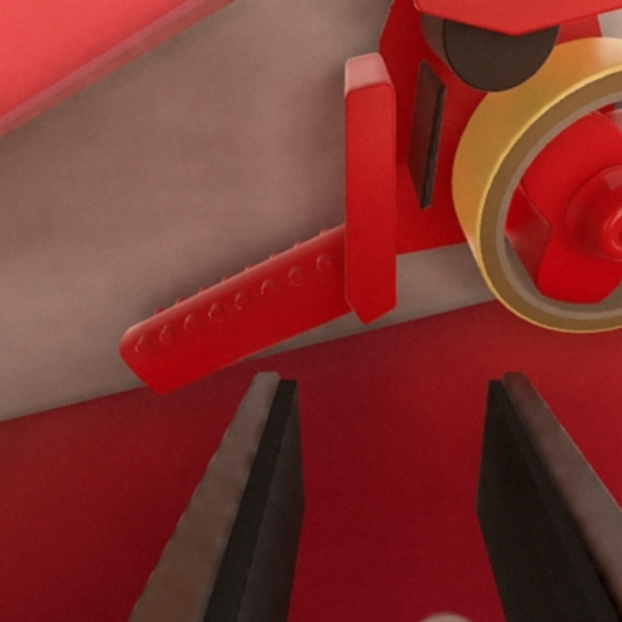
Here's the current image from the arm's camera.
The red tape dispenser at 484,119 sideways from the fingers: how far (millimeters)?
35 right

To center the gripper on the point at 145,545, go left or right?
left

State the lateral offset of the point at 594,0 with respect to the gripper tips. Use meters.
0.050 right

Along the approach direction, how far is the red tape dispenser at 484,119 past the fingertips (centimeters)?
10.5

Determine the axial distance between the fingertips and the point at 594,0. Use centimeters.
6.5

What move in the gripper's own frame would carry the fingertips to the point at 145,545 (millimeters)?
79 left, then 80 down, then 54 forward

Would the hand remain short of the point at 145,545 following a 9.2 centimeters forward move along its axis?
no

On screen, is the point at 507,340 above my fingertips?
yes

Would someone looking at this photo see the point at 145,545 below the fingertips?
yes

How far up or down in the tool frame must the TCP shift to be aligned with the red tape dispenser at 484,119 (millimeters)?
53 up

